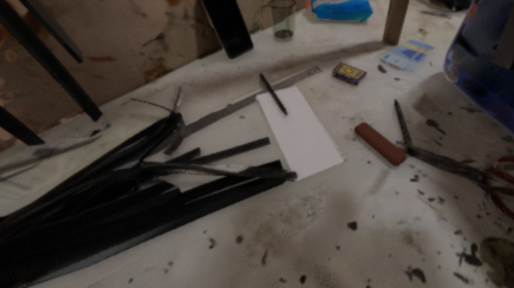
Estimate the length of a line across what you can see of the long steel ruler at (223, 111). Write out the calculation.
Real span ≈ 15.9 cm
Edge pixels: (185, 130), (268, 89)
Apparent span = √((268 − 185)² + (130 − 89)²) = 93 px
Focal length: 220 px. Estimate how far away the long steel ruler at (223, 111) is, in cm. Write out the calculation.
Distance from the camera = focal length × real span / apparent span = 220 × 15.9 / 93 = 37.6 cm
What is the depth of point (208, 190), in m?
0.28
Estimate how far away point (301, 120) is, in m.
0.36
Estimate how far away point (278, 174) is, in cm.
28.3
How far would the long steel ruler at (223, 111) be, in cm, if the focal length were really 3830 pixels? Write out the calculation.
Distance from the camera = focal length × real span / apparent span = 3830 × 15.9 / 93 = 654.8 cm
